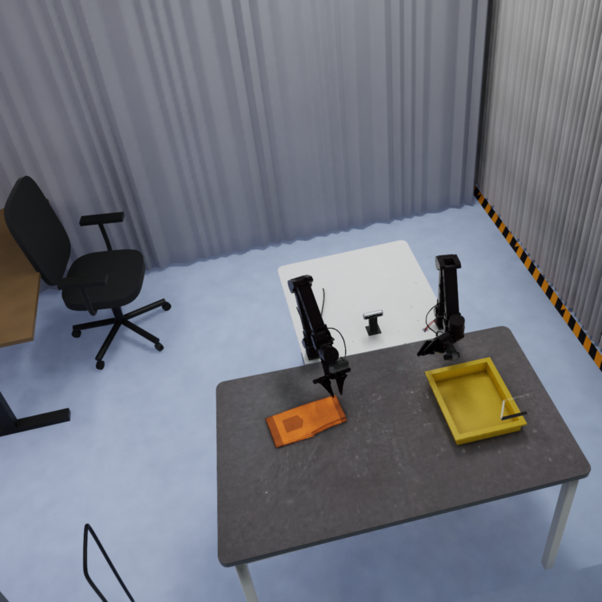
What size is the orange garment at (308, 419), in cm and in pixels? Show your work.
Actual span: about 30.8 cm
Endpoints: (270, 433), (342, 408)
Span in the image = sqrt((342 - 270)^2 + (433 - 408)^2) = 76 px
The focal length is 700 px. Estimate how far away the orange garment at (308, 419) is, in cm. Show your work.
Distance from the camera = focal length * actual span / span in the image = 700 * 30.8 / 76 = 283.7 cm
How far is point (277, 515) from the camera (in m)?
2.529
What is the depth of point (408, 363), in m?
3.001
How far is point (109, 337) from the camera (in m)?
4.258
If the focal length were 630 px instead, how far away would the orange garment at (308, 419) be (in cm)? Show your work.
Distance from the camera = focal length * actual span / span in the image = 630 * 30.8 / 76 = 255.3 cm
